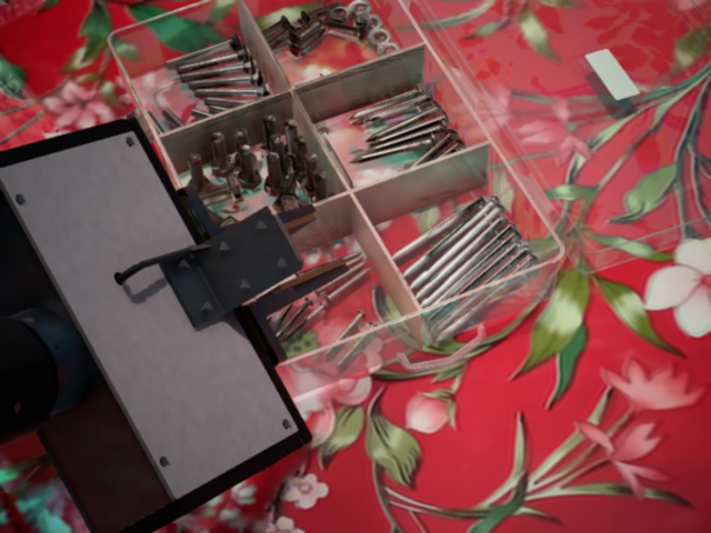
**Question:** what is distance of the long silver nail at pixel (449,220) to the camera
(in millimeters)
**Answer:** 897mm

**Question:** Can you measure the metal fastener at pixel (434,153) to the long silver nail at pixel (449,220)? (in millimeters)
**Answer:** 44mm

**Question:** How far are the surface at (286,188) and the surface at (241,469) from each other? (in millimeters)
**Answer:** 278mm

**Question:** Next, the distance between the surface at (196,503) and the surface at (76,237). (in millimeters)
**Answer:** 103mm

